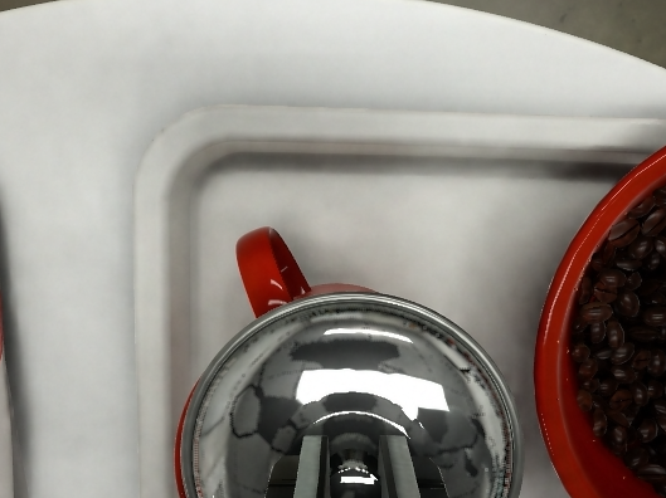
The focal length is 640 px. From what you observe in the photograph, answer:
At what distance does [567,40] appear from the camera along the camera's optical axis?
0.25 m

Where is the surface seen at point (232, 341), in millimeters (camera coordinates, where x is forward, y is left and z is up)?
(172, 27, -25)

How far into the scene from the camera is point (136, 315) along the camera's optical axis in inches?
9.17

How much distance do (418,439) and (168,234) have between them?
119 millimetres

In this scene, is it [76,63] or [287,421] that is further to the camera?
[76,63]

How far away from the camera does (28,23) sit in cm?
25.2

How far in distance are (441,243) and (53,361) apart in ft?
0.55

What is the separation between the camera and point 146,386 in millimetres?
235

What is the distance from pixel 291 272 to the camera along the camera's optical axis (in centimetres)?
23.9

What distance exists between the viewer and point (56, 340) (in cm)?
26.5

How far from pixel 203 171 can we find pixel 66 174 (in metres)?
0.06

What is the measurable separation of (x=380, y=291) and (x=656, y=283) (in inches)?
3.95

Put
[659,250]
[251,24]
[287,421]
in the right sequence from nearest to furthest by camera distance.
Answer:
[287,421] → [659,250] → [251,24]

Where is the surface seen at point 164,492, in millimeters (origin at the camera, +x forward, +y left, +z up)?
(240, 63, -92)

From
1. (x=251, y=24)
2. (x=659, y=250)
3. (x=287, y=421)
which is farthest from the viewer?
(x=251, y=24)

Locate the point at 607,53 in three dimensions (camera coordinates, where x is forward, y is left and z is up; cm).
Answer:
(24.9, -10.6, 7.6)

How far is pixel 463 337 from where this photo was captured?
0.17 meters

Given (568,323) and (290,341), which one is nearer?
(290,341)

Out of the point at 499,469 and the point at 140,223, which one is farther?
the point at 140,223

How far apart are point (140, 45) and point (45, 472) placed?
18.1 centimetres

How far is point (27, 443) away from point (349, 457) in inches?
6.84

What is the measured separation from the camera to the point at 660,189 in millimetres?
217

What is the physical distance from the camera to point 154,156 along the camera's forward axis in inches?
8.92
